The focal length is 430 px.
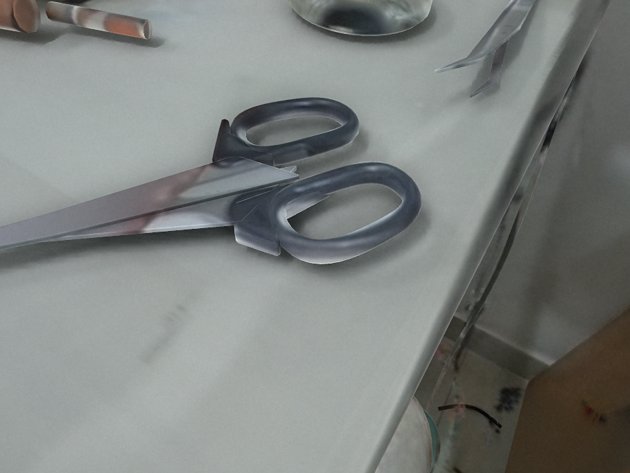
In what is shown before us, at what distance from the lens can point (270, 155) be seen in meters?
0.137

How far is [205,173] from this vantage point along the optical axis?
130mm

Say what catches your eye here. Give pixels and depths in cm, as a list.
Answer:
- dark handled scissors (254, 205): 12.4 cm
- steel tweezers (498, 35): 19.1 cm

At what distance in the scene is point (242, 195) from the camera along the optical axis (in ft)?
0.414

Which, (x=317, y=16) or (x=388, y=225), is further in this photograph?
(x=317, y=16)

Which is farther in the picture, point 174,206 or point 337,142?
point 337,142

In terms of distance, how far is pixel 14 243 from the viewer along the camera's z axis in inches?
4.35

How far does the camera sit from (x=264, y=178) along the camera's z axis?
0.423 ft

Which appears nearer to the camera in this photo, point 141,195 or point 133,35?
point 141,195

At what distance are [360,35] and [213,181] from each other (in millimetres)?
125

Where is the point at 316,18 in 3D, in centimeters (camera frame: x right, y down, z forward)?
(0.1, -10.4, 20.7)

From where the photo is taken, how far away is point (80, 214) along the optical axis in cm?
11.7

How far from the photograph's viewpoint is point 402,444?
452mm

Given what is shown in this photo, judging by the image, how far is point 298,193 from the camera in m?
0.126

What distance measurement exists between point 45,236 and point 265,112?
80mm

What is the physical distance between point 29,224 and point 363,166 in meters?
0.093

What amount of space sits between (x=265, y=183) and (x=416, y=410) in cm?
44.4

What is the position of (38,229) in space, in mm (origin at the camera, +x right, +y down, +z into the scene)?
(-72, -2, 114)
